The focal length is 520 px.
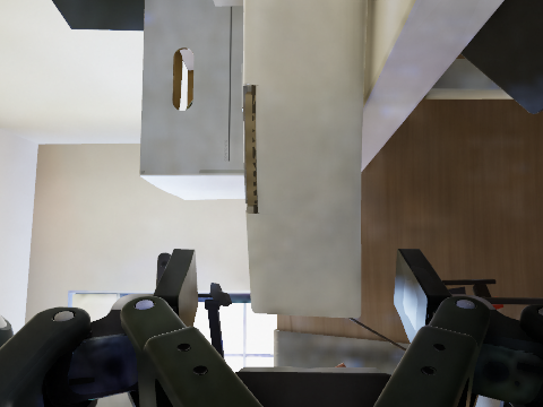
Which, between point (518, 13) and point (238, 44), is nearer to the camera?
point (518, 13)

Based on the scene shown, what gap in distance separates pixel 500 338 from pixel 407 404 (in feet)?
0.160

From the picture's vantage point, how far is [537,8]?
11.4 cm

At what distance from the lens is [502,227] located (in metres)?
1.350

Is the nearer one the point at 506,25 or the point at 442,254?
the point at 506,25

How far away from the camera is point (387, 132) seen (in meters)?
0.221

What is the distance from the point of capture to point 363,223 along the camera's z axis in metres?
1.363

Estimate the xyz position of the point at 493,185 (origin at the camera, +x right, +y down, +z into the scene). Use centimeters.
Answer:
(58.2, -4.6, 136.3)

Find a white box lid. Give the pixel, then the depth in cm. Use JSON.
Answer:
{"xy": [324, 196], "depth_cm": 17.9}

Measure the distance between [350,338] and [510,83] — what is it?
4.079 feet

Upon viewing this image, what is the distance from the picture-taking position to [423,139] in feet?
4.535

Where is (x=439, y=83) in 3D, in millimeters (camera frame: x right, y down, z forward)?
(383, -275, 1187)

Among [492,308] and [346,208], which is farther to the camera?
[346,208]

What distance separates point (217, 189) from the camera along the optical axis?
95.5cm

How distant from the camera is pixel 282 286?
0.191 meters

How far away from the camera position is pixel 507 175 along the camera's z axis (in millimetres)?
1365

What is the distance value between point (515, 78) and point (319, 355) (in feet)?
4.108

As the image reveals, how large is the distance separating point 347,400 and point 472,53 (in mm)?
102
